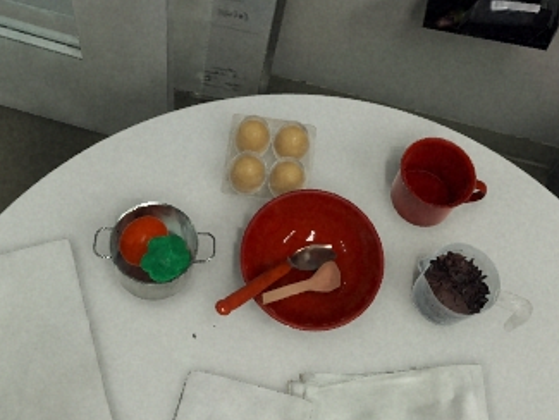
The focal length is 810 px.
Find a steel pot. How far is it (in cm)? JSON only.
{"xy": [138, 288], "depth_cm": 87.5}
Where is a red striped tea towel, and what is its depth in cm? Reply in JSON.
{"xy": [47, 389], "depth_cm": 84.5}
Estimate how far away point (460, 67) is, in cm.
161.4
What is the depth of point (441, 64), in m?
1.618
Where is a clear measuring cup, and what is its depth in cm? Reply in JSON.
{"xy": [442, 317], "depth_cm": 89.5}
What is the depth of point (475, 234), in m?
0.997
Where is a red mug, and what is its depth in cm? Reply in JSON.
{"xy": [418, 202], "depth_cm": 93.6}
